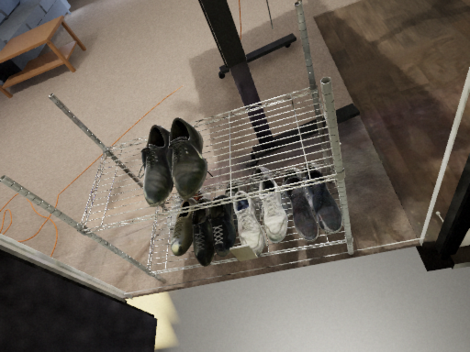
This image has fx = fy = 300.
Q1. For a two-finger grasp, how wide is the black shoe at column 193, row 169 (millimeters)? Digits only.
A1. 97

